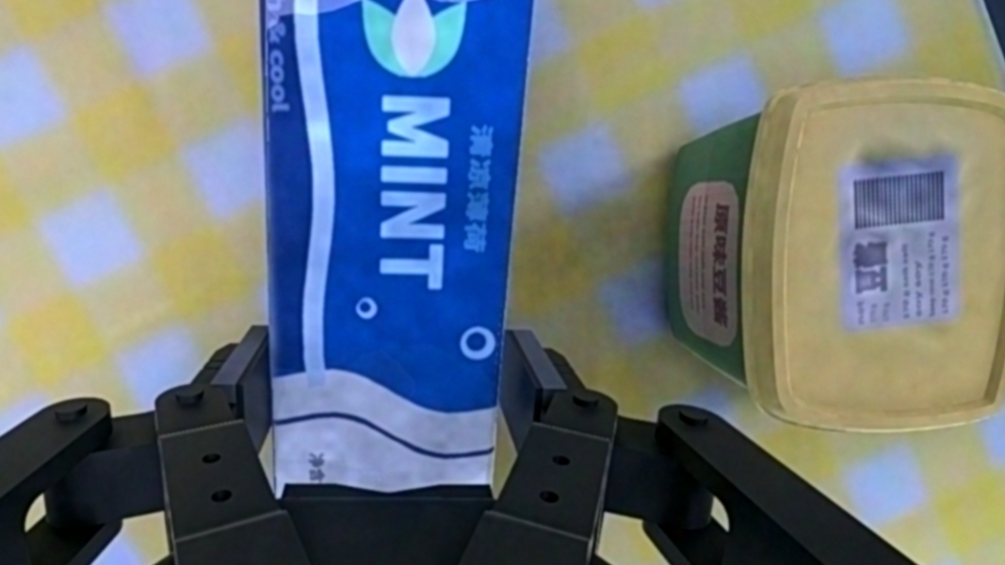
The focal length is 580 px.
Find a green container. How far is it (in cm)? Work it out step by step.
Position in the image: (915, 264)
Edge pixels: (847, 78), (847, 431)
Apparent span = 431 − 78 = 353 px
True span ≈ 8.8 cm
Distance from the camera = focal length × true span / apparent span = 580 × 8.8 / 353 = 14.5 cm
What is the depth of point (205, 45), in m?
0.197
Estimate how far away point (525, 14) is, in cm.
11.7
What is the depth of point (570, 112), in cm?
20.4
